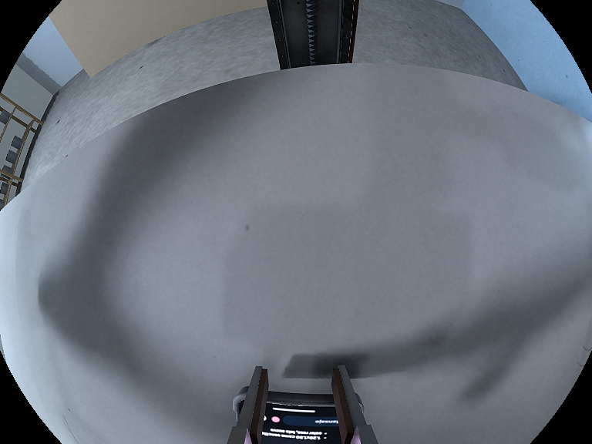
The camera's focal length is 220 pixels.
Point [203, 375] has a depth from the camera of 118 millimetres.
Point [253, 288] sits 129 millimetres from the camera.
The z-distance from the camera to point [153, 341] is 126 millimetres.
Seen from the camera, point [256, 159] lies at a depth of 146 millimetres.
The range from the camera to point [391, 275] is 123 millimetres.
